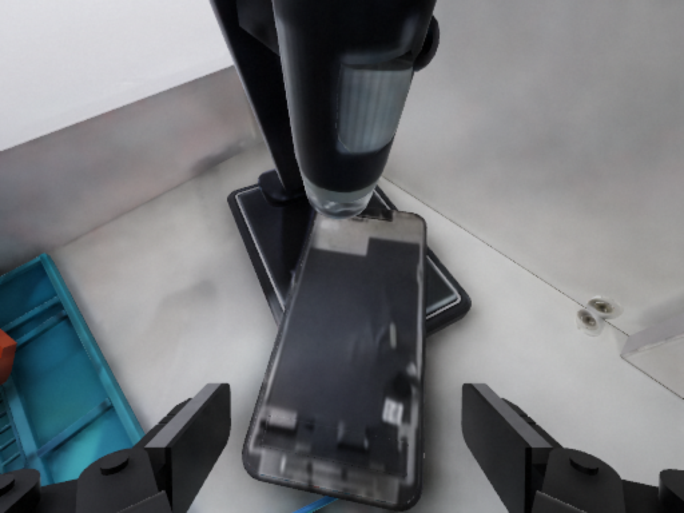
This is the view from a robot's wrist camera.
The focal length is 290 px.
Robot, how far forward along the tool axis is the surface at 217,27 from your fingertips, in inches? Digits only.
5

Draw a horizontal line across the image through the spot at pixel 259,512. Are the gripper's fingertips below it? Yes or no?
No.

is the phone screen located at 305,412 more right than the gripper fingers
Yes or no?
No.

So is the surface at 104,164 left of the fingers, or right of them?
left

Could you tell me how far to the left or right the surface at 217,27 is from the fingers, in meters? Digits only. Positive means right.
-0.10

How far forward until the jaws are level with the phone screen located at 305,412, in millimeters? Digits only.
6

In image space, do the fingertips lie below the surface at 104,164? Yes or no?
Yes.

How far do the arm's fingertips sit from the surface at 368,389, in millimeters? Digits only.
15

